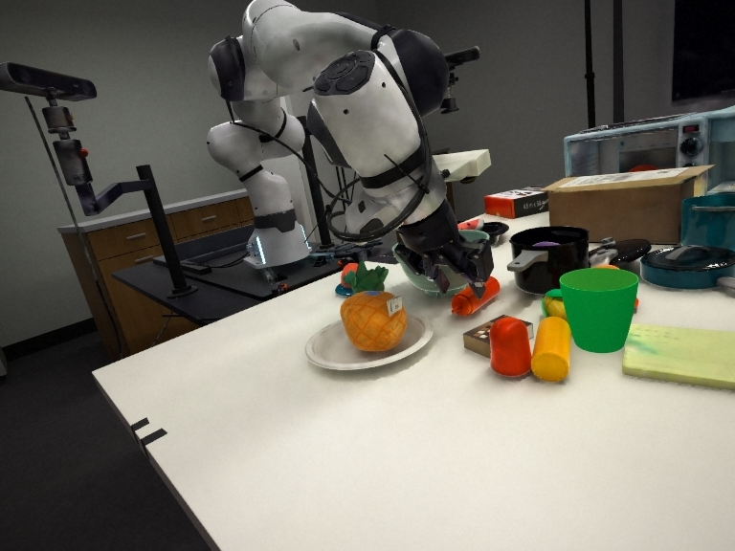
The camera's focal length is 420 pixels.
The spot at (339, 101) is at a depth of 40.3 cm.
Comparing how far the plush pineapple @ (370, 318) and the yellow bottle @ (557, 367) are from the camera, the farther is the plush pineapple.
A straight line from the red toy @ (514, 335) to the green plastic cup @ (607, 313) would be 10.1 cm long.
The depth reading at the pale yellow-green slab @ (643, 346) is 45.0 cm.
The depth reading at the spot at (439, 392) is 45.1 cm.
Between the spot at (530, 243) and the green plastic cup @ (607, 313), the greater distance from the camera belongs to the spot at (530, 243).
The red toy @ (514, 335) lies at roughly 43.6 cm from the camera.
